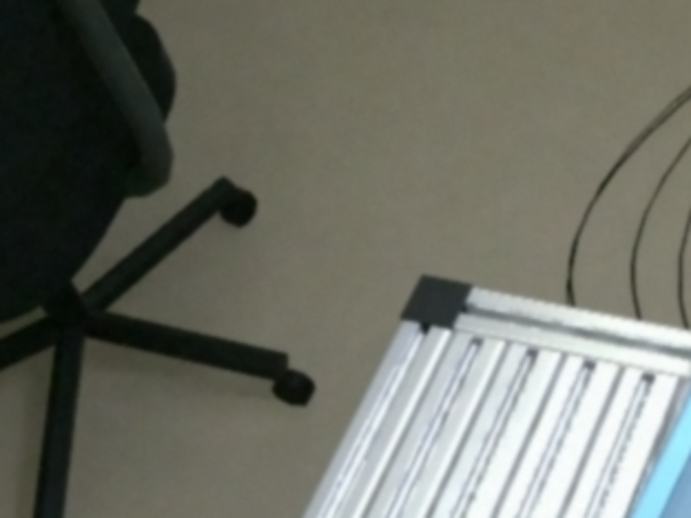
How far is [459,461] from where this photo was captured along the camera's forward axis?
0.986 meters

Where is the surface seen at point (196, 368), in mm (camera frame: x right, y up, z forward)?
(-210, -156, 2241)

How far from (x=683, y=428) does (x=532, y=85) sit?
155.7 cm

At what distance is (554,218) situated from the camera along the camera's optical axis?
7.361 feet

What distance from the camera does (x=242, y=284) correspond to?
91.38 inches

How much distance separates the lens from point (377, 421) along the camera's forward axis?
40.90 inches

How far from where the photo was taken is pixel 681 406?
3.175 feet

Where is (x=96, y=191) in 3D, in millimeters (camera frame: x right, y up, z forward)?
(-279, 75, 1814)

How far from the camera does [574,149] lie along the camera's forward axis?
231.9cm

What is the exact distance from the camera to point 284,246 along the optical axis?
2347 mm

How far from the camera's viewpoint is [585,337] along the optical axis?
1.038 meters

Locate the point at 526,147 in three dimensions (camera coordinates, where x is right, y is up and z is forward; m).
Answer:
(0.271, 0.168, 2.348)

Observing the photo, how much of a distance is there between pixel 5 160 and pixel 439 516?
0.834 meters

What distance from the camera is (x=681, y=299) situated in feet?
6.835
